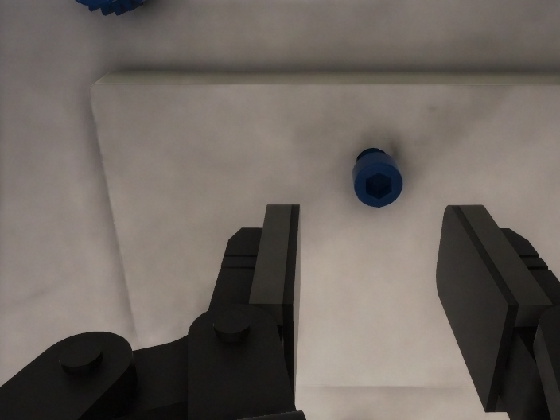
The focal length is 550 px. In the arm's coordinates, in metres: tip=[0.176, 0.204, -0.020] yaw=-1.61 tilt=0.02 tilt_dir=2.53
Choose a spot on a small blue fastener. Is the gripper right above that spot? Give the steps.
Small blue fastener: pixel (368, 176)
Spot straight below the gripper: (361, 195)
Offset right in the picture: about 0.001 m
Offset up in the picture: about 0.005 m
Picture right, in the arm's axes = (cos(yaw), sin(yaw)) = (cos(-1.61), sin(-1.61)) = (-0.039, -0.999)
Picture up, in the arm's axes = (-sin(yaw), cos(yaw)) = (0.999, -0.039)
Move = offset right * picture right + offset up * picture up = 0.001 * (-0.039, -0.999) + 0.005 * (0.999, -0.039) = (0.005, -0.001) m
New position = tip + move = (0.176, 0.204) + (0.005, -0.001) = (0.181, 0.203) m
Length of the move = sqrt(0.005^2 + (-0.001)^2) = 0.005 m
Lined up (within 0.02 m)? 0.005 < 0.02, so yes
